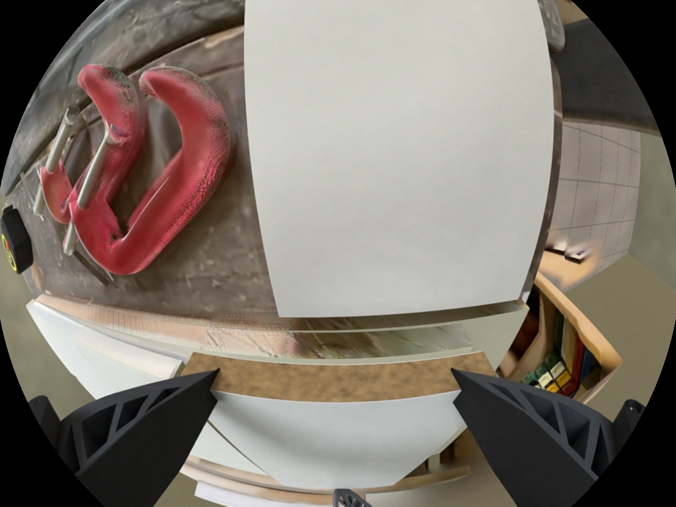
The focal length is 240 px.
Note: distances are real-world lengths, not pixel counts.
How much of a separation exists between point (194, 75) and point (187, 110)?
1.7 centimetres

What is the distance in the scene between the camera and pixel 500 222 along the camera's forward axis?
8.1 cm

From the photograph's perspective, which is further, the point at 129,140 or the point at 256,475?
the point at 256,475

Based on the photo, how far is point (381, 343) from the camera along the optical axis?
0.10 m

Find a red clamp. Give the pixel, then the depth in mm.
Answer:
(192,113), 62 mm

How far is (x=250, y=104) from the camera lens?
64 millimetres

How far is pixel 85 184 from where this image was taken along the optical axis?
0.07m

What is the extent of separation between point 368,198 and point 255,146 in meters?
0.04

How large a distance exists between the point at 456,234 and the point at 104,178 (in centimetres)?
16.7

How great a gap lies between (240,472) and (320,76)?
0.44 meters

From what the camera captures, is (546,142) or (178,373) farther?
(178,373)

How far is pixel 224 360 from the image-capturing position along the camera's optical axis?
0.259 ft

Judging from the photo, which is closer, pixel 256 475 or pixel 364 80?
pixel 364 80

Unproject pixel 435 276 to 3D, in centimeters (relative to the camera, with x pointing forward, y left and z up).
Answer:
(9.2, -4.0, -0.9)

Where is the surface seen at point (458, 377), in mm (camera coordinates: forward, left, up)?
(69, -43, -44)

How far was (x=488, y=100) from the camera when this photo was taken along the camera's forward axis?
0.198 ft

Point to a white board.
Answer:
[405, 425]

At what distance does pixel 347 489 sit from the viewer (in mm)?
171

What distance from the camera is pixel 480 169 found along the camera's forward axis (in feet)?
0.24
